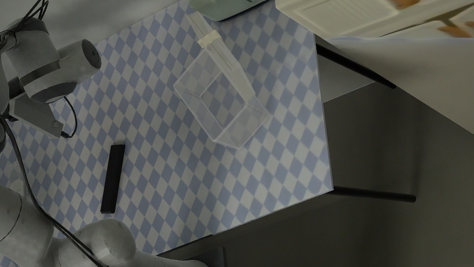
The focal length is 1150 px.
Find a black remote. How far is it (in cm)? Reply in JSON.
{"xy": [109, 206], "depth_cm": 268.7}
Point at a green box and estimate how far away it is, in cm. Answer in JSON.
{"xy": [250, 1], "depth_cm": 256.3}
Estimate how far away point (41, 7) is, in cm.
238.7
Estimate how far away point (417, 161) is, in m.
3.104
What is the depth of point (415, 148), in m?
3.118
